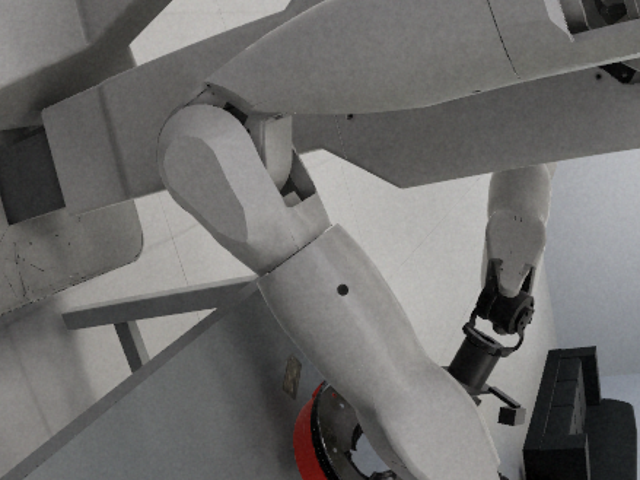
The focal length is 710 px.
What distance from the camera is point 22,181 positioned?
3.185 ft

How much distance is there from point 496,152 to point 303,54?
229mm

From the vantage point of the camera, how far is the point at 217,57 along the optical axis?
770 millimetres

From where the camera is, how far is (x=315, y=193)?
2.176 ft

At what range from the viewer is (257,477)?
2.830ft

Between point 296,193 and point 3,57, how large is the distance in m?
0.454

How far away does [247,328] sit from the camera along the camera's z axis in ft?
2.960

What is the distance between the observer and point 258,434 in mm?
884

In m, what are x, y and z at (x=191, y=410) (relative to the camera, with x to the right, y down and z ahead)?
(-0.144, 0.191, 0.768)

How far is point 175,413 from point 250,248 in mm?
238

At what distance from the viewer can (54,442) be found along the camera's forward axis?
0.601 meters

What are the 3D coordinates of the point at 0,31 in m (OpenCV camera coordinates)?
(-0.406, -0.284, 0.831)

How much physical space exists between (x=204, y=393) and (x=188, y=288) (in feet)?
1.574

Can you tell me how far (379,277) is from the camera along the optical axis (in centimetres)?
64.5

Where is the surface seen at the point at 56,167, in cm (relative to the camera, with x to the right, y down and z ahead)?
(-35.5, -10.6, 91.0)

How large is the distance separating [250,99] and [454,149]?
21.7 cm

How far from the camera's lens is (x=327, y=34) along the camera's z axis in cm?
53.7

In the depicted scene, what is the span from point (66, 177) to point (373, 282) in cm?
49.1
